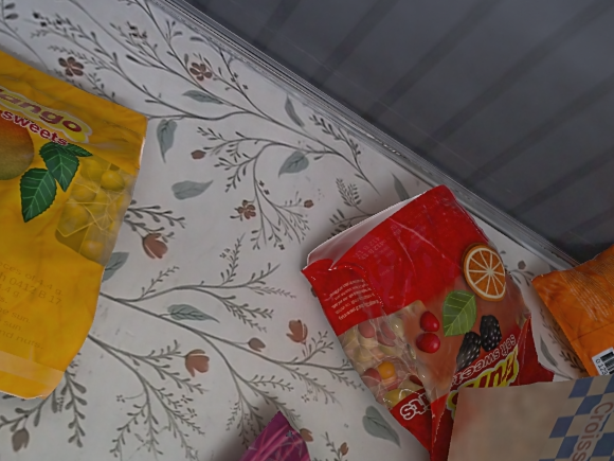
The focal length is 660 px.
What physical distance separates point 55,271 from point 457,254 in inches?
10.28

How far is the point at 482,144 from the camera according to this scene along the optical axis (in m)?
0.576

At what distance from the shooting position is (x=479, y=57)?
1.681 feet

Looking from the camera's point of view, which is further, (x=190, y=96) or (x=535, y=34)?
(x=535, y=34)

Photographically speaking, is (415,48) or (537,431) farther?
(415,48)

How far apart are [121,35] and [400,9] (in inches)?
8.04

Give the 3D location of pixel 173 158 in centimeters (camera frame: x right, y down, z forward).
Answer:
(-8.7, -4.7, 42.7)

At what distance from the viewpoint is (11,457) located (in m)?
0.302

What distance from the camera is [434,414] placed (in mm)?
398

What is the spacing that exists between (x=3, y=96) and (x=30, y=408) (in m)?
0.157

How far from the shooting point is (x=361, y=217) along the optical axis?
496mm

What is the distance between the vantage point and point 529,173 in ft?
1.931

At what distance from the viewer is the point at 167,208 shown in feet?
1.340

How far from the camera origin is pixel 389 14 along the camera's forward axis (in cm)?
50.1

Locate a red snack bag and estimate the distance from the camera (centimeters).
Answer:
(433, 340), 40.0 centimeters

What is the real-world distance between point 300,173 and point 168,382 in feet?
0.622

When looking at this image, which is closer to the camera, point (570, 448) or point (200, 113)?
point (570, 448)

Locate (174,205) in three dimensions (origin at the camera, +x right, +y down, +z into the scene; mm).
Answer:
(-84, -16, 412)
